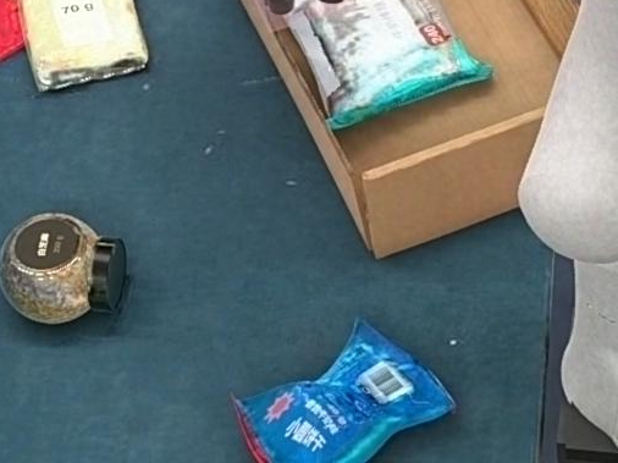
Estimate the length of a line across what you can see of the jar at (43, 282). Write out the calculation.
Real size ≈ 9.6 cm
Edge pixels: (40, 321), (51, 213)
Apparent size = sqrt((51 - 40)^2 + (321 - 213)^2) = 109 px
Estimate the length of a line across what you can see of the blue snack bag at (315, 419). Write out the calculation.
Real size ≈ 16.1 cm
Edge pixels: (256, 457), (415, 358)
Apparent size = sqrt((415 - 256)^2 + (457 - 358)^2) = 187 px
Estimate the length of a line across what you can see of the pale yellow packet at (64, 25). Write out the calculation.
Real size ≈ 11.4 cm
Edge pixels: (23, 35), (135, 9)
Apparent size = sqrt((135 - 23)^2 + (35 - 9)^2) = 115 px
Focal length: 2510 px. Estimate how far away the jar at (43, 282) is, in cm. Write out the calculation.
Depth = focal length * real size / apparent size = 2510 * 9.6 / 109 = 221.1 cm
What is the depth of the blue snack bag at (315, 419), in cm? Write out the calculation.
Depth = focal length * real size / apparent size = 2510 * 16.1 / 187 = 216.1 cm
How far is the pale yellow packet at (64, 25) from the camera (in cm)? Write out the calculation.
Depth = focal length * real size / apparent size = 2510 * 11.4 / 115 = 248.8 cm
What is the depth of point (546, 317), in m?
2.183
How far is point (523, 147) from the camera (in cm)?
221.2
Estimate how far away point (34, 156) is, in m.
2.400
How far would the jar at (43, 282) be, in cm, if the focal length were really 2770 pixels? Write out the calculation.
Depth = focal length * real size / apparent size = 2770 * 9.6 / 109 = 244.0 cm
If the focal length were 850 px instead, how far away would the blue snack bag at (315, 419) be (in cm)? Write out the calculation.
Depth = focal length * real size / apparent size = 850 * 16.1 / 187 = 73.2 cm
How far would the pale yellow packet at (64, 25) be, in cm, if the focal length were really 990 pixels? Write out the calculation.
Depth = focal length * real size / apparent size = 990 * 11.4 / 115 = 98.1 cm
